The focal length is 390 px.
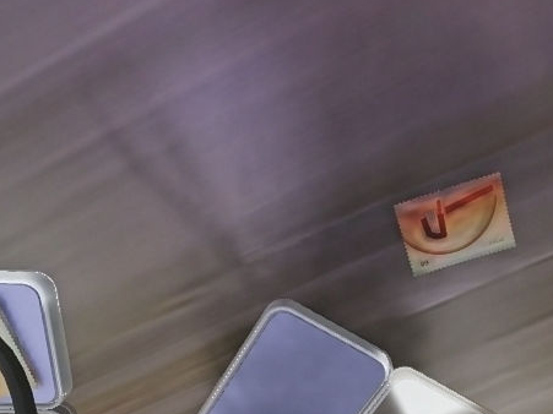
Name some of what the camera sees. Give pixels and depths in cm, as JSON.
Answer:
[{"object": "orange stamp", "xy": [429, 223], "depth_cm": 13.7}]

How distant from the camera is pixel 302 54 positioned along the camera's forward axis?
13.1 centimetres

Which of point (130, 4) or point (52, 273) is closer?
point (130, 4)

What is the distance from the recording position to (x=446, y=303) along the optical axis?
0.145m

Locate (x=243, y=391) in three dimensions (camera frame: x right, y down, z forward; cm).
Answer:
(-1.2, 7.4, 15.8)

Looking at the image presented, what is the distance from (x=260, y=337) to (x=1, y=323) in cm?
9.5

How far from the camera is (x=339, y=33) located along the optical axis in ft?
0.418

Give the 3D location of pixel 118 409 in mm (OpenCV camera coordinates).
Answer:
(-65, 87, 176)

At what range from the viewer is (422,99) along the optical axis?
0.128m

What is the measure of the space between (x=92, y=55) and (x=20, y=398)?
107mm

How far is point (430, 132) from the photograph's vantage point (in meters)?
0.131

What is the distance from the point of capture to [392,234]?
141mm

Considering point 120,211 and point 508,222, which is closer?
point 508,222

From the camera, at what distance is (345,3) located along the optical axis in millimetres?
125

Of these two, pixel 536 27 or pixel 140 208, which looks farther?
pixel 140 208

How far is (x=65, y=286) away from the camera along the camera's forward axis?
16.4 cm

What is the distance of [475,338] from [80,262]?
0.521 ft

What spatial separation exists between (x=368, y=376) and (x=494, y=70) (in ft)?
0.405
